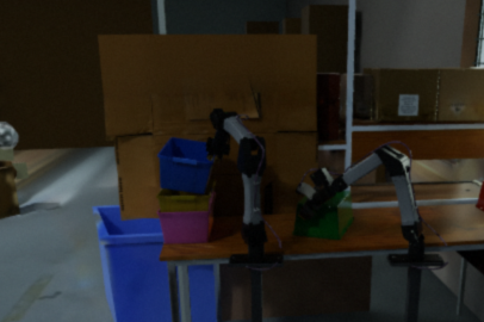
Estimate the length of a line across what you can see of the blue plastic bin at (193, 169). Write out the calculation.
Actual size ≈ 20.9 cm
Opposite edges: (159, 161), (212, 169)
Apparent size = √((212 − 159)² + (169 − 161)²) = 54 px
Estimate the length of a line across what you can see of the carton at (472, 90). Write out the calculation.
Actual size ≈ 26.8 cm
Opposite edges: (472, 66), (472, 121)
Apparent size = 121 − 66 = 55 px
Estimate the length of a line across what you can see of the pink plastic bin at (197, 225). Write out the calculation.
Actual size ≈ 22.4 cm
Opposite edges: (162, 229), (213, 216)
Apparent size = √((213 − 162)² + (229 − 216)²) = 53 px
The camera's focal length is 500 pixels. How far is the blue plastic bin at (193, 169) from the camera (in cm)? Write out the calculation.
Depth = focal length × actual size / apparent size = 500 × 20.9 / 54 = 193.5 cm
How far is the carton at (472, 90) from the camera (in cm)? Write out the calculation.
Depth = focal length × actual size / apparent size = 500 × 26.8 / 55 = 243.6 cm
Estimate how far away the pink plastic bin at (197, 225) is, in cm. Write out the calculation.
Depth = focal length × actual size / apparent size = 500 × 22.4 / 53 = 211.3 cm
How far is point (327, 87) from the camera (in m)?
2.474
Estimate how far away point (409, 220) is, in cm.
187.8
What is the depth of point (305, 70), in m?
2.345
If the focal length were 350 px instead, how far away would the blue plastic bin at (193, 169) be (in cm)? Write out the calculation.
Depth = focal length × actual size / apparent size = 350 × 20.9 / 54 = 135.5 cm
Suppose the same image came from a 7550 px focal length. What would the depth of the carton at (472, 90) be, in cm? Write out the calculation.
Depth = focal length × actual size / apparent size = 7550 × 26.8 / 55 = 3678.9 cm
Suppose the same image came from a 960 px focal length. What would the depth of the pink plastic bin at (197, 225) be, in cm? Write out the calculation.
Depth = focal length × actual size / apparent size = 960 × 22.4 / 53 = 405.7 cm
